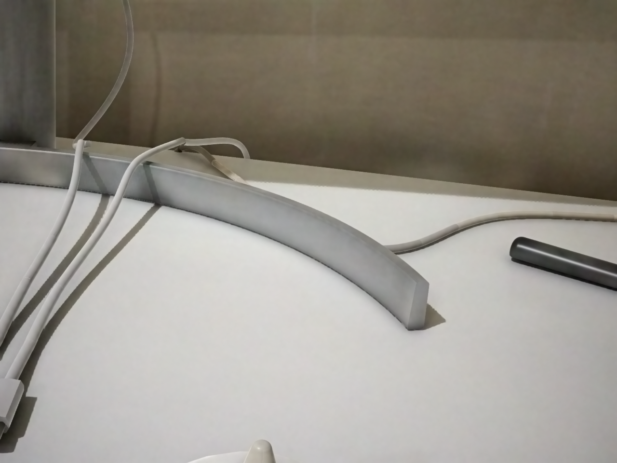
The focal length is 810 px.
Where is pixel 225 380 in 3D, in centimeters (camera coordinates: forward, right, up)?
(26.4, -2.7, -4.9)

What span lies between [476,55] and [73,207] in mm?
280

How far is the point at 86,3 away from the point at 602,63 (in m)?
0.344

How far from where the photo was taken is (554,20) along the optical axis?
52.1 cm

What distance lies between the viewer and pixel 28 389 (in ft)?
0.813

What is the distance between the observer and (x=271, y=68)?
54.6cm

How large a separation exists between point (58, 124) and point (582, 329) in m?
0.393

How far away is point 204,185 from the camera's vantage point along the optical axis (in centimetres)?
41.4

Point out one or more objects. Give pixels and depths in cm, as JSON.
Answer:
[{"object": "monitor", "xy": [374, 268], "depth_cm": 33.6}, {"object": "white cable", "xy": [78, 158], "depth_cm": 41.1}, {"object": "pen", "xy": [546, 256], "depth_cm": 38.7}]

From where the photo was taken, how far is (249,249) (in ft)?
1.244

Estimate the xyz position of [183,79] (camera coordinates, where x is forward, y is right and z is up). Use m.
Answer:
(0.553, -0.086, 0.104)

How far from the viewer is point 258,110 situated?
0.556m

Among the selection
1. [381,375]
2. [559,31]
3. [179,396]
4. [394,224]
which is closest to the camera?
[179,396]

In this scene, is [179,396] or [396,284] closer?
[179,396]

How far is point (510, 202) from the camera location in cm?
50.0

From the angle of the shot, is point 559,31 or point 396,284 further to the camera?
point 559,31

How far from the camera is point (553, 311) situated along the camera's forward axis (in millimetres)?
344

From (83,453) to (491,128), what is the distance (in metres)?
0.397
